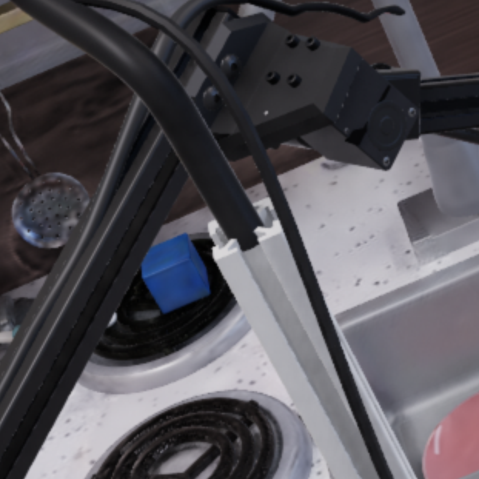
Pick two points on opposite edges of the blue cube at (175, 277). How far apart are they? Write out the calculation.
Real size ~ 4.0 cm
Edge pixels: (161, 243), (187, 304)
Size in the image = sqrt((187 - 161)**2 + (304 - 243)**2) = 66 px
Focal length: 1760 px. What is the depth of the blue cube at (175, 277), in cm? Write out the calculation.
Distance = focal length * real size / size in the image = 1760 * 4.0 / 66 = 106.7 cm
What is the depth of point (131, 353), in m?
1.03
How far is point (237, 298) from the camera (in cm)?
48.9
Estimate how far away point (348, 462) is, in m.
0.53
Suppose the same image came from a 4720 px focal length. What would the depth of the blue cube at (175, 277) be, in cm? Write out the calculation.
Distance = focal length * real size / size in the image = 4720 * 4.0 / 66 = 286.1 cm
